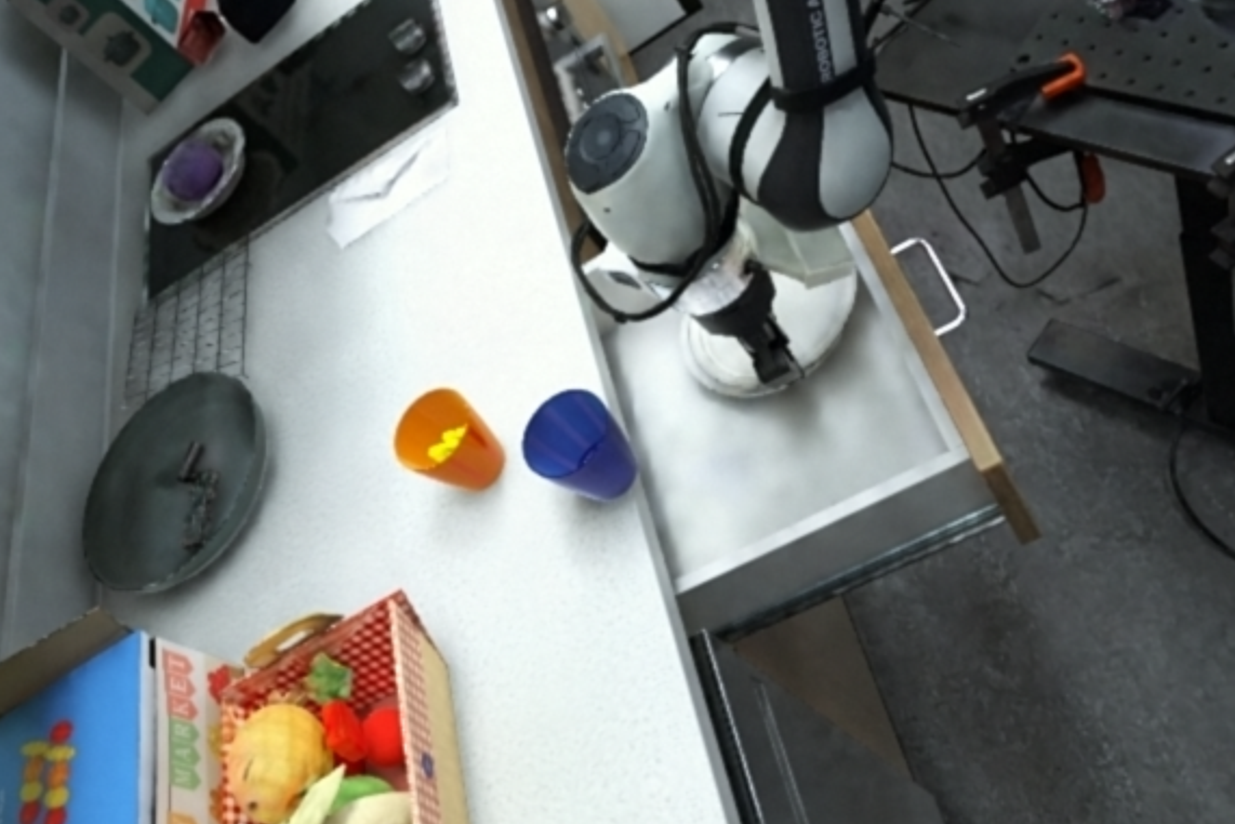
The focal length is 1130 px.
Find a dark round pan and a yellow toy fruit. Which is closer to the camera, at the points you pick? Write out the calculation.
Dark round pan: pixel (156, 437), depth ≈ 129.5 cm
Yellow toy fruit: pixel (295, 742), depth ≈ 85.1 cm
Depths: 85.1 < 129.5
Closer to the camera: yellow toy fruit
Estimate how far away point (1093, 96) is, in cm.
99.3
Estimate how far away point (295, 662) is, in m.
0.920
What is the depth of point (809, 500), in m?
1.023
